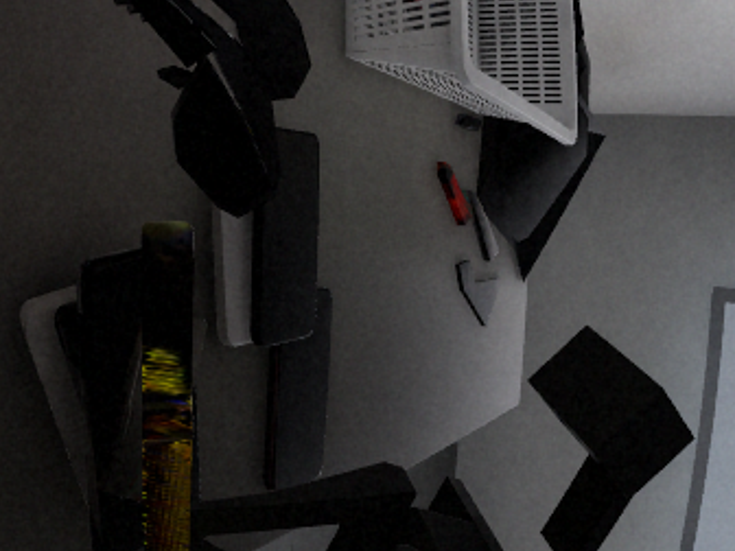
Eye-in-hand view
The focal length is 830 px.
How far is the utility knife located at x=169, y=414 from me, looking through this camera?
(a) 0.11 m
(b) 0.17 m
b
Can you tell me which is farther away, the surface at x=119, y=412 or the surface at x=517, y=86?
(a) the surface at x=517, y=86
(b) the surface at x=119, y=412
a
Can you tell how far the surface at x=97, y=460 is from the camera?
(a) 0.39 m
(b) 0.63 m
a
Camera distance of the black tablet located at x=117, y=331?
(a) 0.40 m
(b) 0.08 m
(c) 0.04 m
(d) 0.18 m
a
